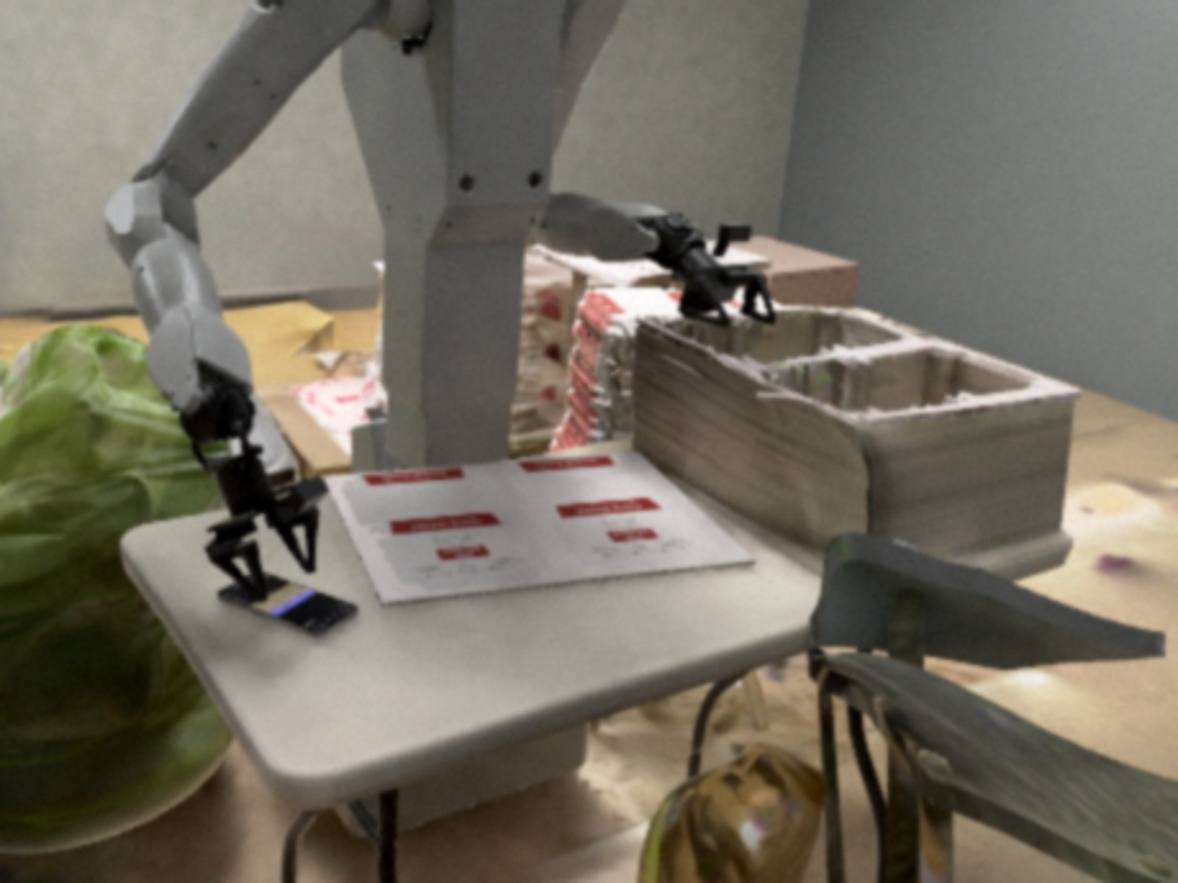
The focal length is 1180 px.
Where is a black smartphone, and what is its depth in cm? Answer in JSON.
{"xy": [281, 604], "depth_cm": 139.8}
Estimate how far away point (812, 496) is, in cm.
159.9
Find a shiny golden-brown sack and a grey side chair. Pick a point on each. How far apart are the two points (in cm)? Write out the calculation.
Shiny golden-brown sack: pixel (760, 843), depth ≈ 127.5 cm
Grey side chair: pixel (971, 622), depth ≈ 151.3 cm
Offset across the image ≈ 38.0 cm
Depth offset = 151.3 - 127.5 = 23.8 cm
Straight-line distance = sqrt(offset across the image^2 + depth offset^2) = sqrt(38.0^2 + 23.8^2) = 44.8 cm
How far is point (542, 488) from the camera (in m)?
1.766
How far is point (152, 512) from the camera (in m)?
1.805
